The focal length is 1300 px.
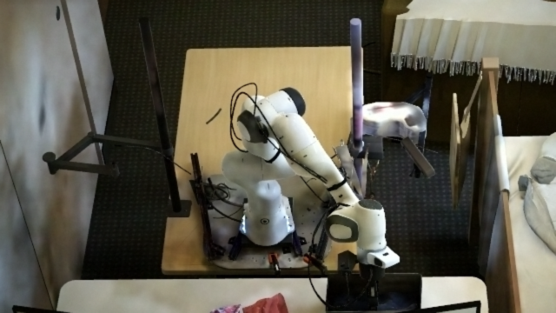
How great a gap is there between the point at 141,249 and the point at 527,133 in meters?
1.690

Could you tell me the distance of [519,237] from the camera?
4520 millimetres

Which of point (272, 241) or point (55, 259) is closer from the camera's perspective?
point (272, 241)

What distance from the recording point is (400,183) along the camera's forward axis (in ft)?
18.326

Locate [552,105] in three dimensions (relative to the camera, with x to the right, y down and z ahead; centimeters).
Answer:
(112.1, -20.7, 530.2)

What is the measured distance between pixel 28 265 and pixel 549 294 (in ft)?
5.847

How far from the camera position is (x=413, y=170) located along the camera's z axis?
4.054 meters

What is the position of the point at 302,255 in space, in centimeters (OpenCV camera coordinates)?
(8.4, 33.3, 438.8)

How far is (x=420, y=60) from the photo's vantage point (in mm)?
5231

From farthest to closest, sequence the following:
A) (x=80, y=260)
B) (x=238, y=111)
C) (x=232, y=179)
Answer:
(x=80, y=260) > (x=238, y=111) > (x=232, y=179)

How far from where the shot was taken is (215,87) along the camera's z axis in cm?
498.2

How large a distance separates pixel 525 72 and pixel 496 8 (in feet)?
0.981

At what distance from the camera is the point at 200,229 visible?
14.804 ft

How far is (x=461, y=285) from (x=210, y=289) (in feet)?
2.580

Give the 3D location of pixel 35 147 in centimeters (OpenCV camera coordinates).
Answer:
(-86.4, -3.2, 462.5)

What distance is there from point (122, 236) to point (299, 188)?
1.164m

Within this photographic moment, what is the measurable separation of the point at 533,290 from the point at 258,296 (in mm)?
966

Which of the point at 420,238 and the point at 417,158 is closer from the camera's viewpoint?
the point at 417,158

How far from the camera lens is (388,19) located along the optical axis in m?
5.179

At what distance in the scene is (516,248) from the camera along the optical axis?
4.490 meters

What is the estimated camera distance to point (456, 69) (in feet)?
17.148

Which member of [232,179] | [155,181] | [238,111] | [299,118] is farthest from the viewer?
[155,181]
